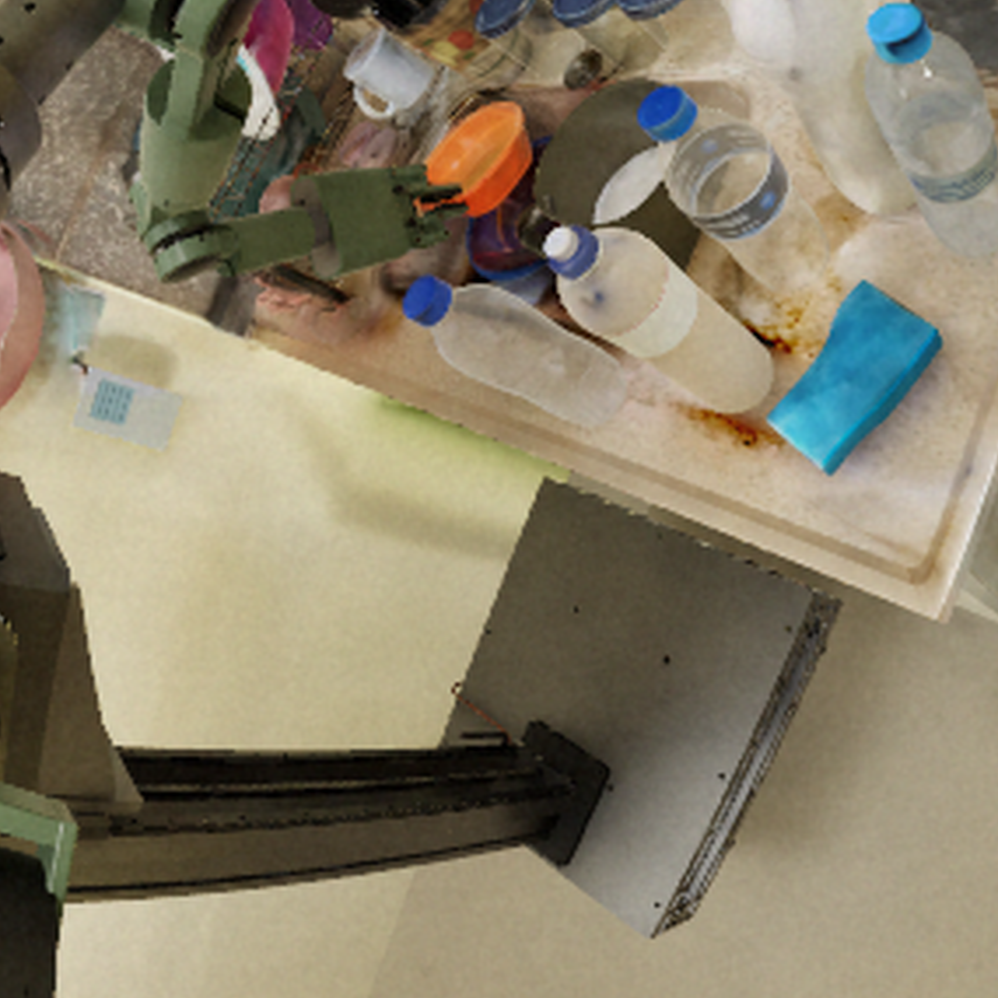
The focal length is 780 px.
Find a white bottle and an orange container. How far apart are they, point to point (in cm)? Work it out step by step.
White bottle: at (656, 330), depth: about 45.2 cm
Orange container: at (474, 155), depth: about 87.6 cm
Gap across the image: about 37.4 cm
Depth gap = 87.6 - 45.2 = 42.4 cm
Total distance = sqrt(gap across the image^2 + depth gap^2) = sqrt(37.4^2 + 42.4^2) = 56.5 cm
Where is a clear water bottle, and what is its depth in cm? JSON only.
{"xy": [726, 155], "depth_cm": 43.4}
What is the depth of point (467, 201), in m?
0.788
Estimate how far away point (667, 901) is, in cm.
103.7
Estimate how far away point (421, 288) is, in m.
0.503
